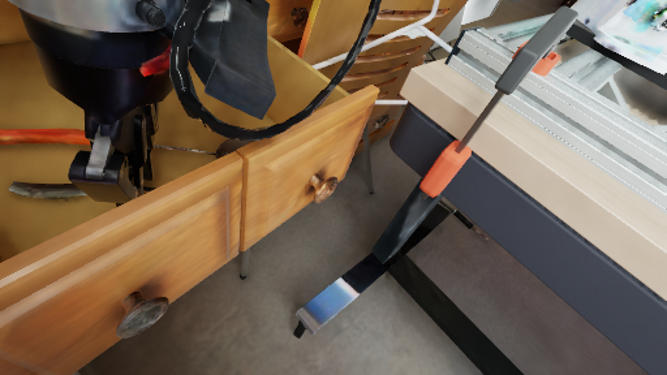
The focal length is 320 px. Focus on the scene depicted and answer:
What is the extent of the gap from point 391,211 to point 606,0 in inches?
33.80

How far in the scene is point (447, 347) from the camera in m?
0.887

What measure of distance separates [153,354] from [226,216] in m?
0.666

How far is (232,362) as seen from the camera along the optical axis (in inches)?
28.91

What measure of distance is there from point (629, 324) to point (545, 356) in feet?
2.978

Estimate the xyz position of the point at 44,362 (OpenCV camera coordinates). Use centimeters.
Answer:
(-17.4, 10.5, 19.0)

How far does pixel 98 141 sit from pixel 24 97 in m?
0.266

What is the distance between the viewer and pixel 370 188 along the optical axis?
1.145 metres

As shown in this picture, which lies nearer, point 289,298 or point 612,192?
point 612,192

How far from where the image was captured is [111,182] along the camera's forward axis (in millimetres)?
203

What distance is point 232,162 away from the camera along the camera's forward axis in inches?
8.66

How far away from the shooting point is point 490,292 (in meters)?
1.039

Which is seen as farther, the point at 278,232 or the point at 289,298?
the point at 278,232

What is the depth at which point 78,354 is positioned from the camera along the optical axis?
21.2 cm

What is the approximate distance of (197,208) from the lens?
210 mm

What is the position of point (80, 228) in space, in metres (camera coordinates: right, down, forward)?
(-0.133, 0.022, 0.166)

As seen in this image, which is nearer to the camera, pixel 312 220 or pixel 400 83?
pixel 400 83

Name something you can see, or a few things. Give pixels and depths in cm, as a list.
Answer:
- metal spoon [43,193]: 29.4 cm
- white coat hanger [418,30]: 46.5 cm
